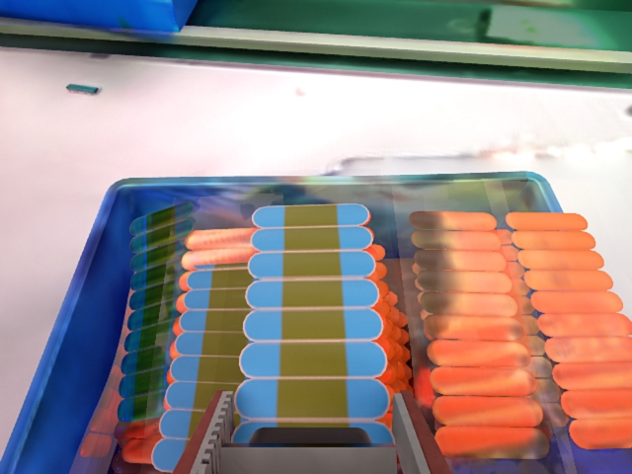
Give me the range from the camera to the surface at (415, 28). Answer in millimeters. approximately 747 millimeters
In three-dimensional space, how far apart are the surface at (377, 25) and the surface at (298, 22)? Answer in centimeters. approximately 16.1 centimeters
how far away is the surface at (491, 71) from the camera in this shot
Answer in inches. approximately 26.0 inches
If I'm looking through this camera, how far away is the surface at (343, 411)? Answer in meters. approximately 0.149 meters
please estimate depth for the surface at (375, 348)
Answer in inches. approximately 6.4 inches
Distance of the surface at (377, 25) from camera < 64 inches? yes
